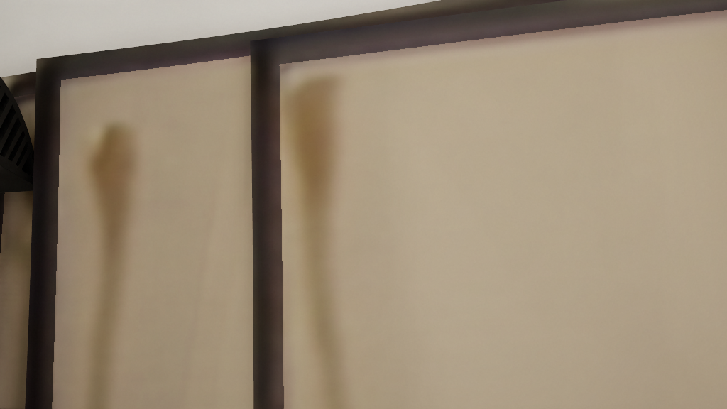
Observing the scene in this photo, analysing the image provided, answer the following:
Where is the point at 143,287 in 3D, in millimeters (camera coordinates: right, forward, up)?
(-42, 145, -16)

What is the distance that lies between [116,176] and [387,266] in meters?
0.058

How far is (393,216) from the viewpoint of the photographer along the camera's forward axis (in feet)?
0.441

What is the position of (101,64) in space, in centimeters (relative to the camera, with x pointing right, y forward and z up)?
(-5.4, 15.7, 2.9)

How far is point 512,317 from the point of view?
0.127m

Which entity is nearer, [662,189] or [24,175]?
[662,189]

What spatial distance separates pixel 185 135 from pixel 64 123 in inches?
0.99

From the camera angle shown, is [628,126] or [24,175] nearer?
[628,126]

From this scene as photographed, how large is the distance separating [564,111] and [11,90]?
0.119 m

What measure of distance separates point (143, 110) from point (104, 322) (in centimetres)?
4.2

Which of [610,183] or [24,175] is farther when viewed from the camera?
[24,175]

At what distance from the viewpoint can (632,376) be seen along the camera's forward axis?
0.122 m

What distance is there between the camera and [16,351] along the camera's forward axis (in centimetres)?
15.3

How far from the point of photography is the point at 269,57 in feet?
0.478

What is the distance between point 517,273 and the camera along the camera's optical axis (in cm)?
12.8

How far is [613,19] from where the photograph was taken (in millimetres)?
135

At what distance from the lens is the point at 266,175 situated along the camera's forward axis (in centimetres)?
14.3

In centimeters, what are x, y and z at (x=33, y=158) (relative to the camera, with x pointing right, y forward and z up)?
(-6.7, 15.5, 0.9)

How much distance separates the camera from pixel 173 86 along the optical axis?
0.501 ft

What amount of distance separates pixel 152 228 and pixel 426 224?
0.175 ft

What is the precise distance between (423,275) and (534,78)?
1.55 inches
